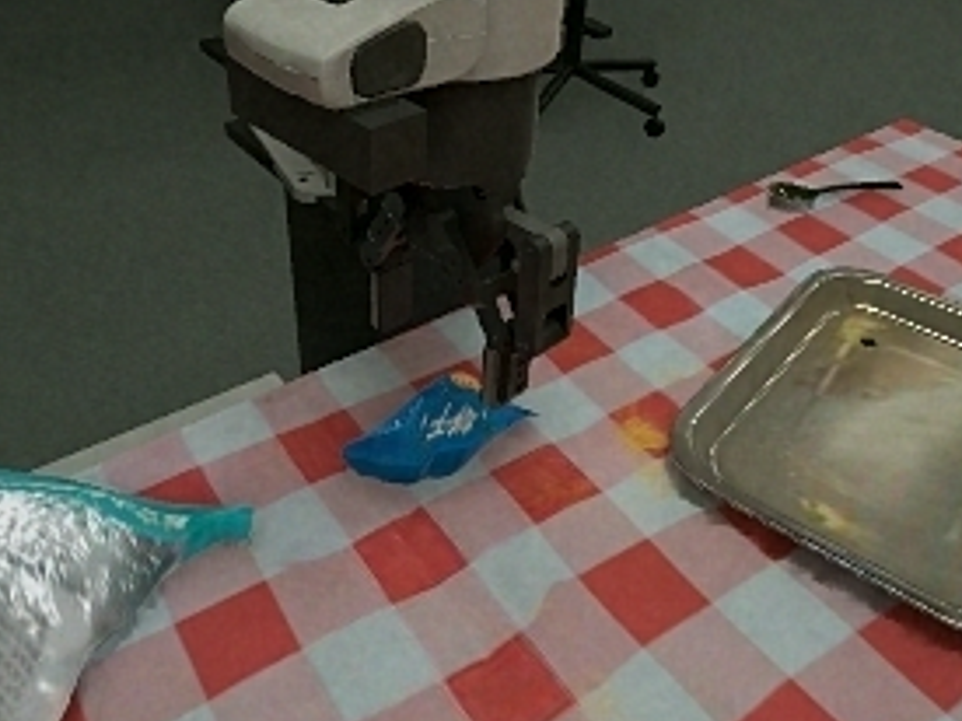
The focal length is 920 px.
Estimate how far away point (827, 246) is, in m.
0.692
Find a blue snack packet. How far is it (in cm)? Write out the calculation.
Pixel: (414, 446)
Edges: (412, 398), (462, 468)
Size in pixels = √((462 − 412)² + (468 − 398)²) = 86 px
Actual size ≈ 4.5 cm
Distance from the camera = focal length × actual size / size in pixels = 920 × 4.5 / 86 = 48.1 cm
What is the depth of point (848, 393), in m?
0.548
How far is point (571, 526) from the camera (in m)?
0.454
